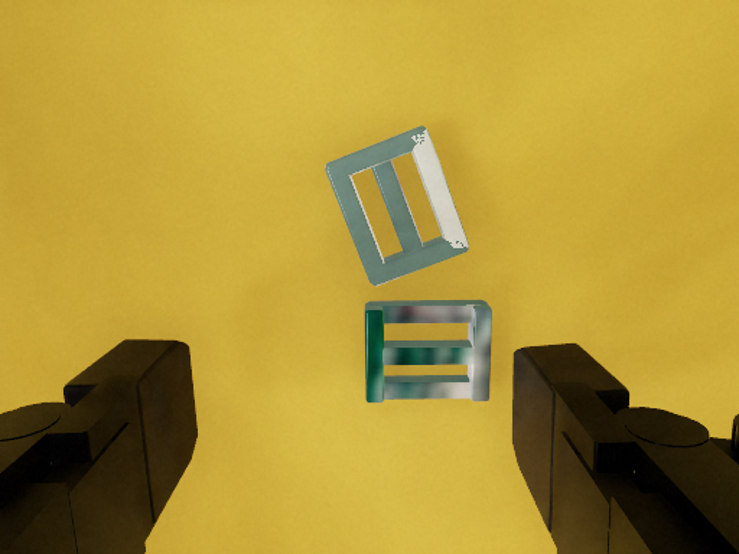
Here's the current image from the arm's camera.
the surface at [259, 155] depth (from camera): 0.096 m
the plastic clip seen at [479, 361] z distance from camera: 0.098 m
distance from the plastic clip seen at [479, 361] to the surface at [308, 348]: 0.028 m
sensor-to-surface at [657, 309] distance: 0.101 m
the surface at [485, 155] camera range: 0.096 m
the surface at [290, 284] depth: 0.100 m
the surface at [624, 69] camera range: 0.093 m
the surface at [624, 69] / the surface at [290, 284] distance: 0.060 m
